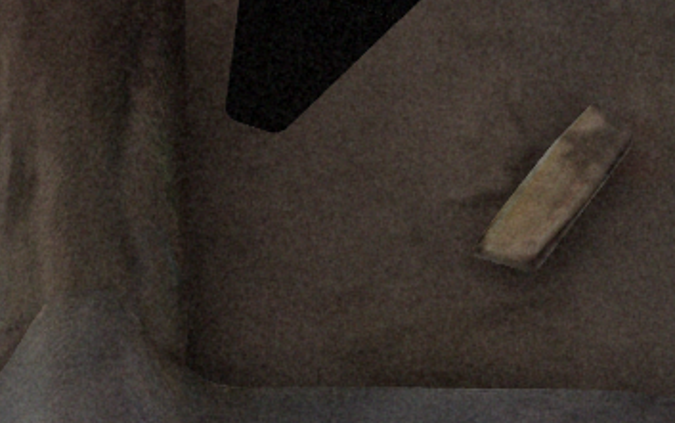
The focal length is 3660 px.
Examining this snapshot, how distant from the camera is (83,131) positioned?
71.2 centimetres

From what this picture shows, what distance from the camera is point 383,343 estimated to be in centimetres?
72.6

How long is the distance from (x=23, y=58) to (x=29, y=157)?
1.22 inches

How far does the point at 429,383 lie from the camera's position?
718 mm

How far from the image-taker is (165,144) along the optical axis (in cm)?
72.2

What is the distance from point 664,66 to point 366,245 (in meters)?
0.093

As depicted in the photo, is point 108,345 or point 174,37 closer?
point 108,345

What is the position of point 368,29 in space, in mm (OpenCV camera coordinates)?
(5, -31, 632)

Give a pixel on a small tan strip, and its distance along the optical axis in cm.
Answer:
(542, 198), 75.7 cm

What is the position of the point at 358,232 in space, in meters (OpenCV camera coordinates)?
(0.004, 0.004, 0.751)

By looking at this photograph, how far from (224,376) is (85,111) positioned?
5.8cm

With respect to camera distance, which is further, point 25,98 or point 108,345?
point 25,98

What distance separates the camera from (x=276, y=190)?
75.9 cm

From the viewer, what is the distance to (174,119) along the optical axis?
732mm

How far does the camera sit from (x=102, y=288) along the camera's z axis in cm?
68.2

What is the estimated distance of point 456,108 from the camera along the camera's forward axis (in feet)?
2.573

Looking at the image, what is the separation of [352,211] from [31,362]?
10.7 centimetres
